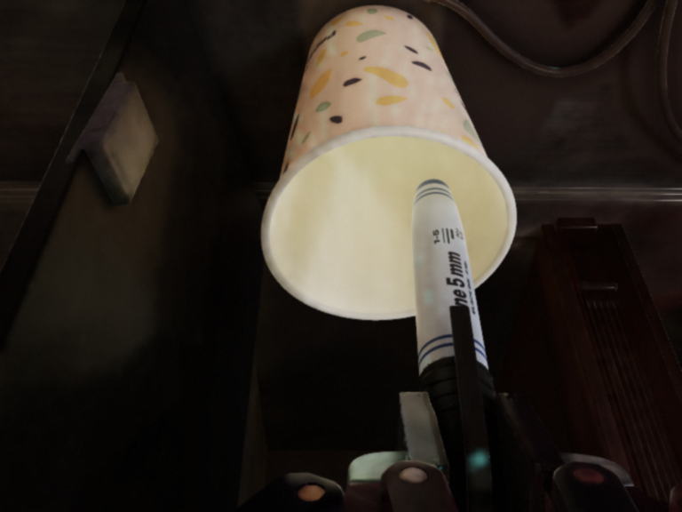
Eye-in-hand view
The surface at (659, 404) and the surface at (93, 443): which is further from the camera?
The surface at (659, 404).

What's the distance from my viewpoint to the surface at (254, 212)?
Approx. 35.3 cm.

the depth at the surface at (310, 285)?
Approx. 26.7 cm.

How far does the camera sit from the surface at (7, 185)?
Approx. 36.4 cm.

